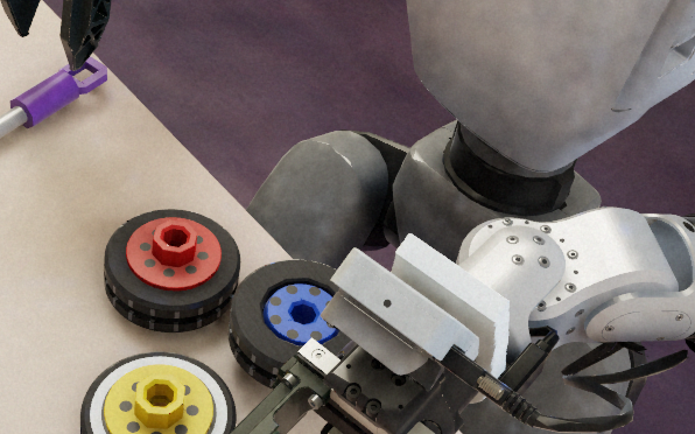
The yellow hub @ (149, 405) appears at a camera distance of 47 centimeters.
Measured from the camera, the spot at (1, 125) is 62 centimeters away.
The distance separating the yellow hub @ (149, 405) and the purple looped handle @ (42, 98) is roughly 24 centimeters.
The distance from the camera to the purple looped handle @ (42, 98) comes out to 63 centimeters.
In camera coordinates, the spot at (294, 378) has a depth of 43 centimeters.
